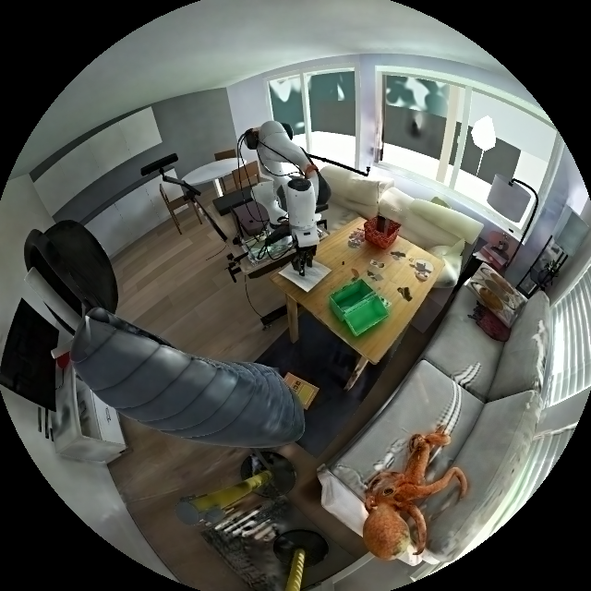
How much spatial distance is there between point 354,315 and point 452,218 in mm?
1534

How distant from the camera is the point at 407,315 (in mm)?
660

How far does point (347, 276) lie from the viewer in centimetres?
79.1

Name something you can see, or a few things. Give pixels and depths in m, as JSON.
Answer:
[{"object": "quilted garment", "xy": [249, 411], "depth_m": 0.404}, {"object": "red woven basket", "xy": [386, 243], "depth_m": 0.834}, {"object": "pale green pillow", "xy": [446, 221], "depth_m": 1.426}, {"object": "barrier post", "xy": [278, 476], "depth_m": 0.997}, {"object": "patterned cushion", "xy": [509, 308], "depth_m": 0.979}, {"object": "white kitchen paper", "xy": [307, 280], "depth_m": 0.791}]

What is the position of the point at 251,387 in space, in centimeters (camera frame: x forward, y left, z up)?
(41.7, 9.3, -19.4)

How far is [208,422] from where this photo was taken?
13.09 inches

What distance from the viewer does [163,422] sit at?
28.7 cm

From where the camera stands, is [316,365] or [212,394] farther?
[316,365]

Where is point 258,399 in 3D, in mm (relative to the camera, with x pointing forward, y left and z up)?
(428, 82, -228)

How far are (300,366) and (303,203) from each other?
86.1 centimetres

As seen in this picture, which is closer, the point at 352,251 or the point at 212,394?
the point at 212,394

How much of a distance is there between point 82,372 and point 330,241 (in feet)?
3.107

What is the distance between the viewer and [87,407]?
943 millimetres

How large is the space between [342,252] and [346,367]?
620 mm

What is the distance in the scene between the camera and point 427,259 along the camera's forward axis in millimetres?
815

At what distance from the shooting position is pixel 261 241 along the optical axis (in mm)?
1390

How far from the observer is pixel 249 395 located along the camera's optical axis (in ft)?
1.338

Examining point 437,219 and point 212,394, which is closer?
point 212,394
